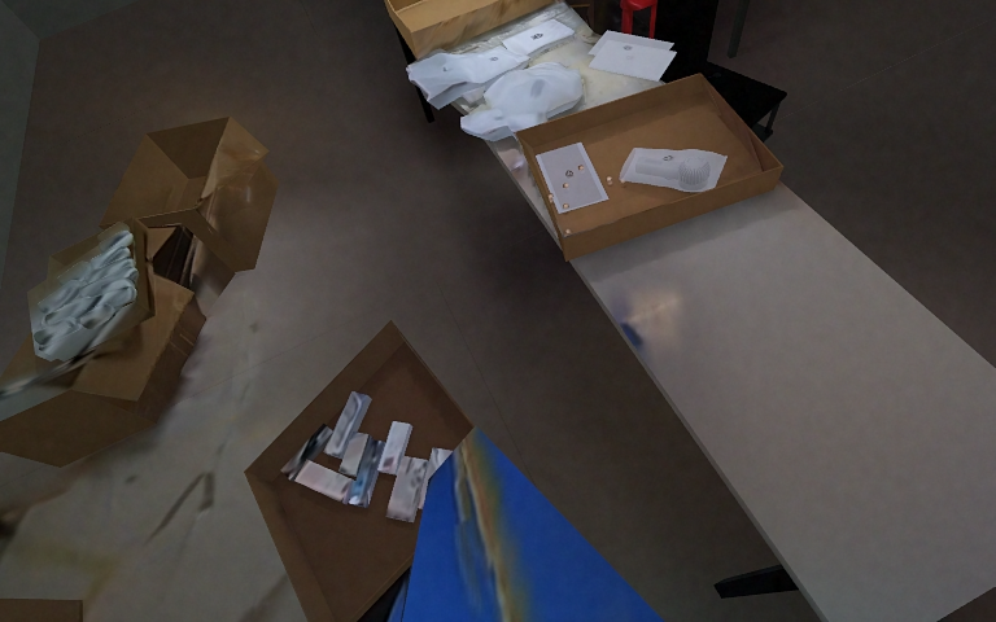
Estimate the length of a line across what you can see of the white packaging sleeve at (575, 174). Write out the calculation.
Physical size ≈ 10.6 cm
Edge pixels: (548, 186), (593, 168)
Apparent size = √((593 − 548)² + (186 − 168)²) = 48 px
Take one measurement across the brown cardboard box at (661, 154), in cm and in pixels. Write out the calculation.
Physical size ≈ 44.1 cm
Edge pixels: (542, 196), (746, 125)
Apparent size = √((746 − 542)² + (196 − 125)²) = 216 px
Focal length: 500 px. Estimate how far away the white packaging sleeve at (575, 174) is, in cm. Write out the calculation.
Distance = focal length × physical size ÷ apparent size = 500 × 10.6 ÷ 48 = 110.4 cm
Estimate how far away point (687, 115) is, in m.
1.126
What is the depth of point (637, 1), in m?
2.003
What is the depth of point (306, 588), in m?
1.076
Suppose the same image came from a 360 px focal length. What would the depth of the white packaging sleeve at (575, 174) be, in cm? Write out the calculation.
Distance = focal length × physical size ÷ apparent size = 360 × 10.6 ÷ 48 = 79.5 cm
